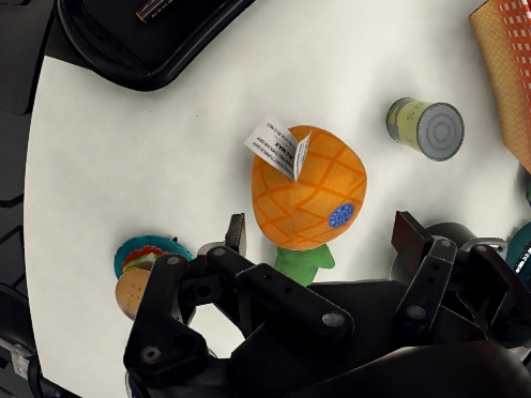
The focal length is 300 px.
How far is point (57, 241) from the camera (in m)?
0.305
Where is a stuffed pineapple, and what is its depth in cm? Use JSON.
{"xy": [294, 196], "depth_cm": 17.6}
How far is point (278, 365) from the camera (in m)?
0.070
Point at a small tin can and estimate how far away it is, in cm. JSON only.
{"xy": [415, 120], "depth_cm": 18.2}
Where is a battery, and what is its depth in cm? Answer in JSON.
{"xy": [150, 8], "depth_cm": 19.0}
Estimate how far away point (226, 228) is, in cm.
28.6
